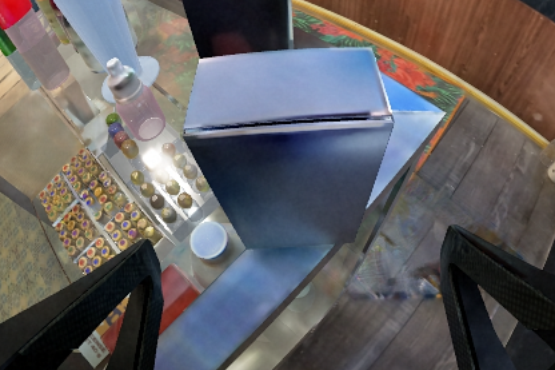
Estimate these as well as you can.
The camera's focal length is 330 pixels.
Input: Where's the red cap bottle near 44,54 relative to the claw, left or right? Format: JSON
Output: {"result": "left"}
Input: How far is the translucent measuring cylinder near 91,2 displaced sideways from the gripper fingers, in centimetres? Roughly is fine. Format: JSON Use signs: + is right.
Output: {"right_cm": -13}
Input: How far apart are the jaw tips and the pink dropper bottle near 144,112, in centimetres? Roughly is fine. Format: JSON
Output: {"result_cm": 15}
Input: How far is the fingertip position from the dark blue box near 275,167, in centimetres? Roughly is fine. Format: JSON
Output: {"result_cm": 3}
